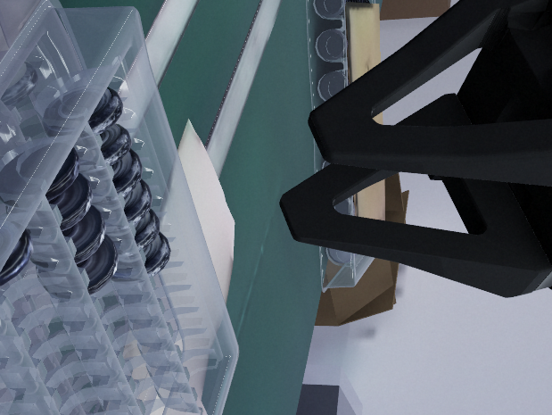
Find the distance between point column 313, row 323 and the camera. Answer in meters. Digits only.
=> 1.248
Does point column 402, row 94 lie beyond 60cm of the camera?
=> Nope.
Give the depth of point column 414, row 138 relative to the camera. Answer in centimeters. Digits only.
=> 24.5
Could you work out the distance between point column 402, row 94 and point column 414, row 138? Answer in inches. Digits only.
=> 0.7
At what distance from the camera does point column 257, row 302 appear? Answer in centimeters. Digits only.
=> 100.8
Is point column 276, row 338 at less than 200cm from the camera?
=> Yep.
